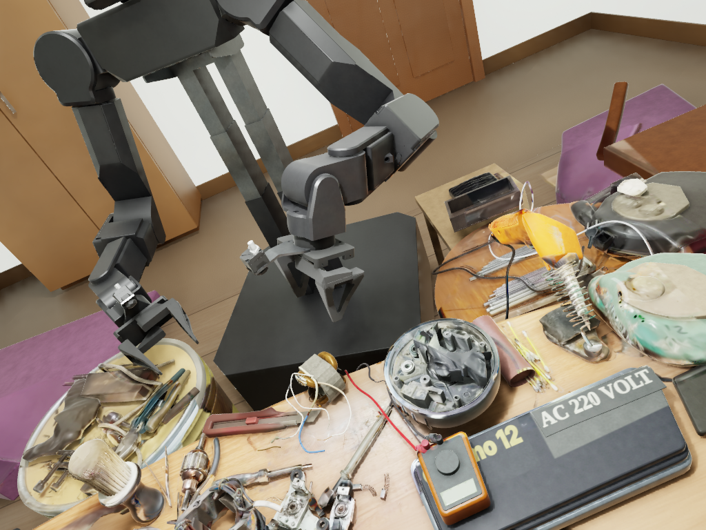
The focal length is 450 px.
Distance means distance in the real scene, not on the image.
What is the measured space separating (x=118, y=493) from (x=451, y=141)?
2195mm

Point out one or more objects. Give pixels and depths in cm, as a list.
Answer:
- dark open box [500,201]: 105.5 cm
- off-white angular block [625,186]: 89.6 cm
- orange multimeter [464,492]: 45.6 cm
- orange soldering gun [562,239]: 56.1 cm

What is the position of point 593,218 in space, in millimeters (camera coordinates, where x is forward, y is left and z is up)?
(912, -484, 94)

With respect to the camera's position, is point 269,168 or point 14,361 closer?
point 269,168

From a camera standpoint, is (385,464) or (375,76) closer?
(385,464)

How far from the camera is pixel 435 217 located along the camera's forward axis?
4.332ft

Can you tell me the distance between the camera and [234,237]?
93.96 inches

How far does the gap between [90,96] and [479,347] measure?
86.3 cm

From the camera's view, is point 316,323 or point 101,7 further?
point 316,323

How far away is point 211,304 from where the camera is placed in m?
1.970

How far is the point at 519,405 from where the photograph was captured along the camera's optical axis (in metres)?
0.568

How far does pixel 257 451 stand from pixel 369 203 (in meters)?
1.648

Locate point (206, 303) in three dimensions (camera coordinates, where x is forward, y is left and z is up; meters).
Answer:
(1.992, 0.645, -0.168)

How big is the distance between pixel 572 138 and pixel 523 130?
0.540 m

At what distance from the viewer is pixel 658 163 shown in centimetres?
111.2

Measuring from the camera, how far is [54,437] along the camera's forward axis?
0.902 m

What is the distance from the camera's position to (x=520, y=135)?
7.179 feet

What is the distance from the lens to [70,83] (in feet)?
2.890
